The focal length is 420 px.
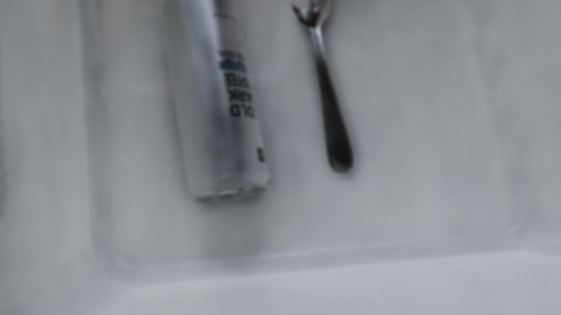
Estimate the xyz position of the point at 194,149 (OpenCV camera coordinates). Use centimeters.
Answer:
(-6.1, -0.6, 27.8)

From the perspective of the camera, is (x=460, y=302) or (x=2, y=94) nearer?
(x=2, y=94)

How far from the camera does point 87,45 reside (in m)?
0.322

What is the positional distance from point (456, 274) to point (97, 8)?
32.5 cm

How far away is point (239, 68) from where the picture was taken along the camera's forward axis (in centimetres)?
29.5

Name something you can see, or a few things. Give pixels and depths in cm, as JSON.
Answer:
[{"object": "silver can", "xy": [201, 103], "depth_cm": 27.9}, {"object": "metal spoon", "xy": [332, 115], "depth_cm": 34.2}]

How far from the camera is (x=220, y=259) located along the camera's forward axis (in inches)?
12.30

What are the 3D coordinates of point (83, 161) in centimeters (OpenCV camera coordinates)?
(-14.8, 0.2, 28.6)

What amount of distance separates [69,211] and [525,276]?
0.824ft

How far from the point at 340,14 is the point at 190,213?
8.01 inches

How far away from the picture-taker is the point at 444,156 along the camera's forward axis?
35.3 cm

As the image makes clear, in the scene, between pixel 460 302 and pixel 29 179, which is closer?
pixel 29 179

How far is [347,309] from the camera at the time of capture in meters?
0.195

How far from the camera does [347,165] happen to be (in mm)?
335

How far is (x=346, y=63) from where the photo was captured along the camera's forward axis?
358 millimetres

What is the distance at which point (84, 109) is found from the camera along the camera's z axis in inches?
12.00

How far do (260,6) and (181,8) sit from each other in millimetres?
86
